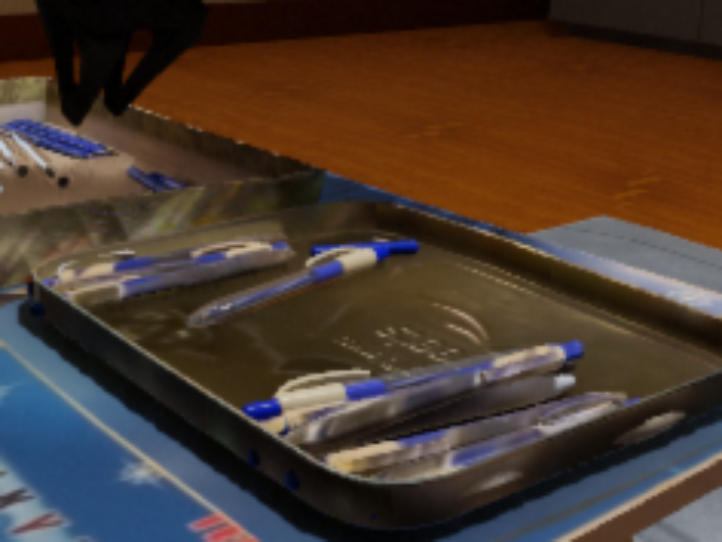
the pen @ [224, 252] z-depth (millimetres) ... 582
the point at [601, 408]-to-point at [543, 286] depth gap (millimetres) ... 147
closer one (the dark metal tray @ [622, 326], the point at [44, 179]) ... dark metal tray @ [622, 326]
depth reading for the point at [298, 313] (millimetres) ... 533
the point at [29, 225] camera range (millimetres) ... 548
